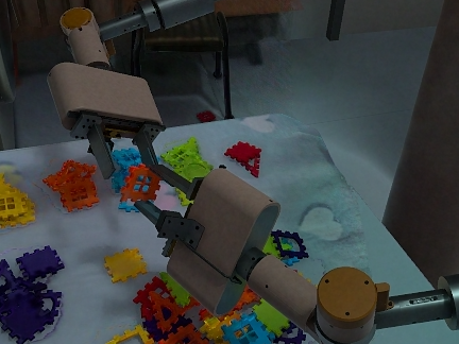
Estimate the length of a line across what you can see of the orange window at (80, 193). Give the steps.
Actual size ≈ 5.1 cm
Edges: (61, 199), (96, 190)
Apparent size = √((96 - 61)² + (199 - 190)²) = 36 px
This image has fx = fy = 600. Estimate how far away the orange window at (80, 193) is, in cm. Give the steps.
Depth = focal length × actual size / apparent size = 600 × 5.1 / 36 = 85.0 cm
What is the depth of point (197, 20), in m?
1.855
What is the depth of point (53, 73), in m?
0.788
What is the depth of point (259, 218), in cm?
63.6
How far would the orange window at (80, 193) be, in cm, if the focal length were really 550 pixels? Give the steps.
Depth = focal length × actual size / apparent size = 550 × 5.1 / 36 = 77.9 cm
